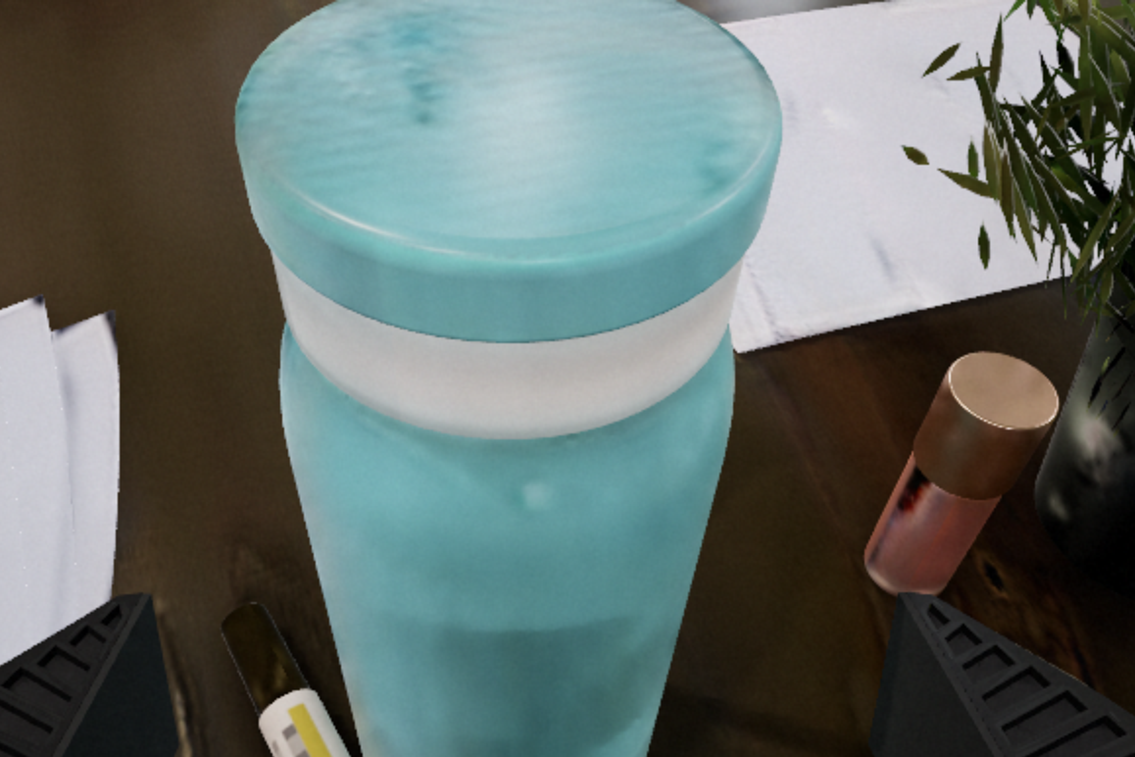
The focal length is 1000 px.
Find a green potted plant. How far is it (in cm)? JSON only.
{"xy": [1094, 440], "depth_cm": 27.6}
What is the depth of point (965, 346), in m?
0.372
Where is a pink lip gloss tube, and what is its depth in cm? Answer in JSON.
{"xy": [920, 516], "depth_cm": 27.2}
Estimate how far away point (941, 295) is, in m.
0.386
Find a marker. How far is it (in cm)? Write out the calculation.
Pixel: (296, 742)
Endpoints: (258, 717), (311, 690)
Apparent span = √((311 - 258)² + (717 - 690)²) = 59 px
Actual span ≈ 1.5 cm
Distance from the camera = focal length · actual span / apparent span = 1000 · 1.5 / 59 = 25.4 cm
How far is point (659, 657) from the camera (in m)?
0.175
